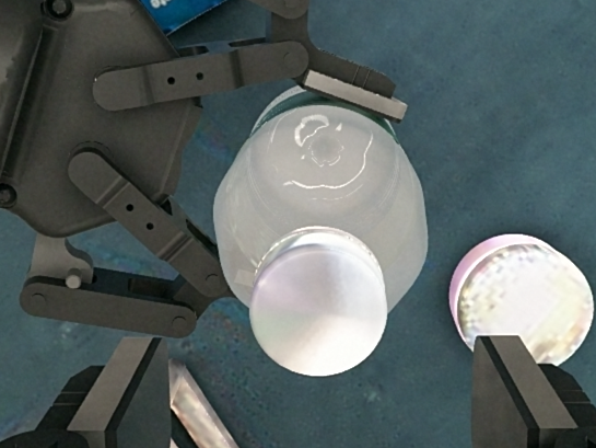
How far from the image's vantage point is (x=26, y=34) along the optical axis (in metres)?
0.258

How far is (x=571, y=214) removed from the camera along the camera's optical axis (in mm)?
423

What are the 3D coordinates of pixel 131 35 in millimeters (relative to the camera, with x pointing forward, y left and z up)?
(280, 52, 59)

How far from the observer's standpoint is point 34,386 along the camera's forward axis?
0.446 m

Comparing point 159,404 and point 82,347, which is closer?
point 159,404

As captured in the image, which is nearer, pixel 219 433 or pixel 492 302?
pixel 492 302

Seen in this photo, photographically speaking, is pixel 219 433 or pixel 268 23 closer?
pixel 268 23

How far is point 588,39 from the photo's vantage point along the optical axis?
1.323 ft

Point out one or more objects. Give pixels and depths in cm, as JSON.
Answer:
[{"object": "white organizer", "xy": [191, 401], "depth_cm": 43.5}, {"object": "round container", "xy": [481, 250], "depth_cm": 41.5}]

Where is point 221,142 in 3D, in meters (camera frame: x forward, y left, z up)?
(0.416, 0.035, 0.038)

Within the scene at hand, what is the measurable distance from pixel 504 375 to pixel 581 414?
0.012m

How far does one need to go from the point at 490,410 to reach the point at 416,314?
0.298 metres

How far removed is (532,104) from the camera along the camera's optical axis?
411 mm

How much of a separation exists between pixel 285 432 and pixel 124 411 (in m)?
0.338

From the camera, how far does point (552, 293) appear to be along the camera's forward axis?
397mm

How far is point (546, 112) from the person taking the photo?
1.350 ft

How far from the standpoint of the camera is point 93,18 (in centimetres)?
27.7

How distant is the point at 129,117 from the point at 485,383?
177 mm
